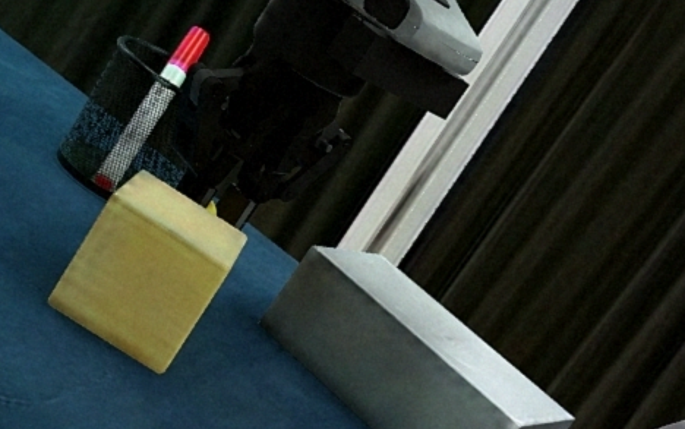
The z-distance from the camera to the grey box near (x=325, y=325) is 81.9 cm.
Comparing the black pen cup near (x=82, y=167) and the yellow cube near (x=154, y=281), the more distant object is the black pen cup.
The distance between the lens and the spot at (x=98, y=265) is 67.8 cm.
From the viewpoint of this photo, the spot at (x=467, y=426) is 76.6 cm away.
